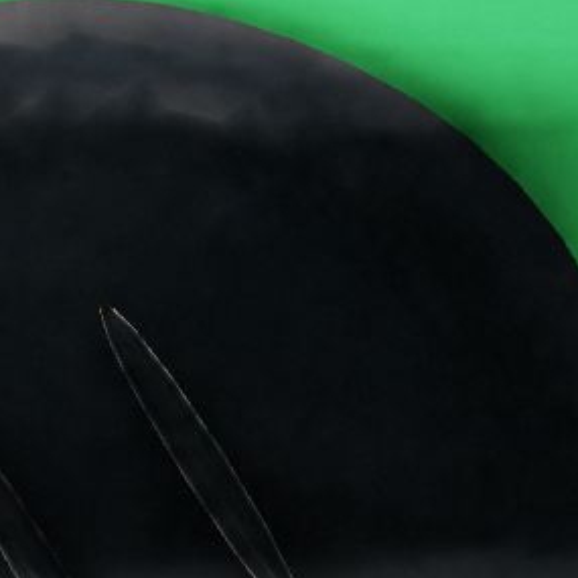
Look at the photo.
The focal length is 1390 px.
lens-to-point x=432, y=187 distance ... 11.1 cm
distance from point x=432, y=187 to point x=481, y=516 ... 2.6 cm
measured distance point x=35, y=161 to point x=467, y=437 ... 4.1 cm
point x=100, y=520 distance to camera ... 10.5 cm
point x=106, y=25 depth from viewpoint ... 11.1 cm
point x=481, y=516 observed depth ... 11.0 cm
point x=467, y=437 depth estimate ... 11.0 cm
